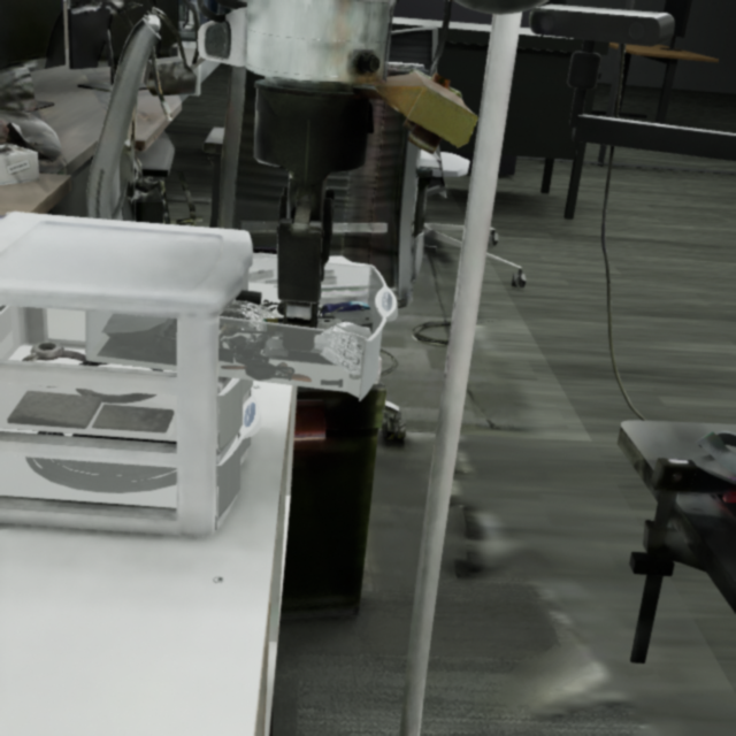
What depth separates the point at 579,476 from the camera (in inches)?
99.05

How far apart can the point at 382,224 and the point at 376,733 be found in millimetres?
1125

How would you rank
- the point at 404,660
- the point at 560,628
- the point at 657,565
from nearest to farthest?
the point at 657,565 < the point at 404,660 < the point at 560,628

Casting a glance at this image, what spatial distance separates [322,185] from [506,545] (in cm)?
171.8

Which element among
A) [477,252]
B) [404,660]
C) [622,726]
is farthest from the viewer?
[404,660]

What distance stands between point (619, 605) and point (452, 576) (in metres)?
0.364

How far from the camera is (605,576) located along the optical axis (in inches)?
82.62

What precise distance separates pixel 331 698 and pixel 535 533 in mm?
759

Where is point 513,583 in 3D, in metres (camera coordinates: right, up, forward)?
(0.322, -0.477, 2.046)

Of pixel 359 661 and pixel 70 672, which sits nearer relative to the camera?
pixel 70 672

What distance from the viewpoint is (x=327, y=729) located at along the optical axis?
1.612 m

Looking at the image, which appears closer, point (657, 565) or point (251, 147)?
point (657, 565)

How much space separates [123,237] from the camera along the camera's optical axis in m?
0.709

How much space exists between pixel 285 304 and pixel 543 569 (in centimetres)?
162.2

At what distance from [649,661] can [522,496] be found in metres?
0.628

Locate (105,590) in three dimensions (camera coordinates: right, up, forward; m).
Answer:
(-0.168, -0.142, 0.590)

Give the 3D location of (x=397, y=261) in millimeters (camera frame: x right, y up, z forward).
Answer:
(71, 257, 2238)

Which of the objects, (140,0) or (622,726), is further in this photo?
(140,0)

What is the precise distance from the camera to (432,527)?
1.305 metres

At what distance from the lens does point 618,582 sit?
6.831 feet

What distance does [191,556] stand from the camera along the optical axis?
2.073 feet

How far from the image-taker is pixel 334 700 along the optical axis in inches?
65.99

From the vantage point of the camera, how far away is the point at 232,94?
6.685 ft
